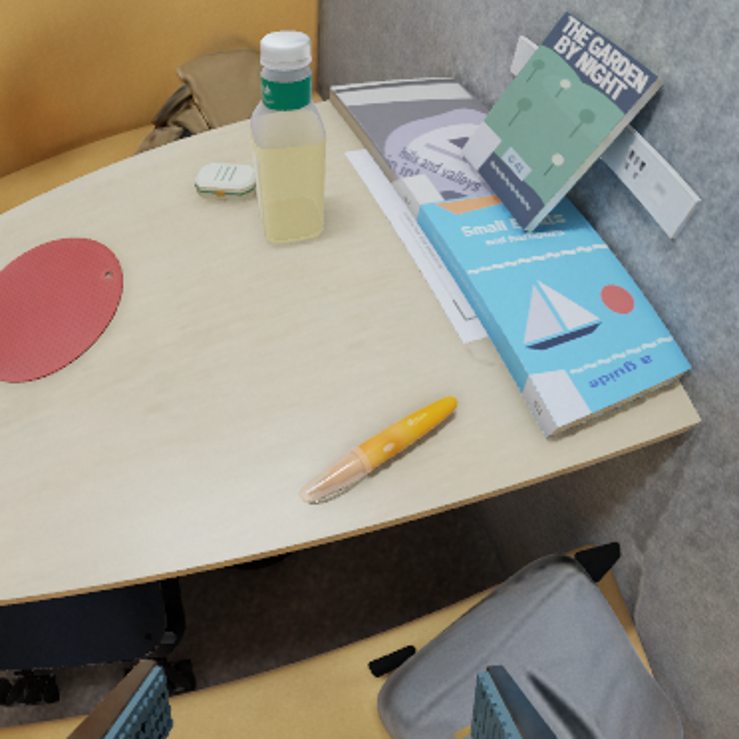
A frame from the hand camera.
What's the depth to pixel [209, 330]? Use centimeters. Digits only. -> 42.1
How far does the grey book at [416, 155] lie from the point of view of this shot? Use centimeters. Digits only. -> 53.6
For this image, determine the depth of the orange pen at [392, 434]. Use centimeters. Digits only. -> 36.6
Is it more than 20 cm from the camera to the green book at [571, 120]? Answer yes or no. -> Yes.
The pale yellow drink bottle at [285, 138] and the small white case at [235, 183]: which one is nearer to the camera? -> pale yellow drink bottle
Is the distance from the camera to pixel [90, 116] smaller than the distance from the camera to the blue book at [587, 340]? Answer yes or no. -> No.
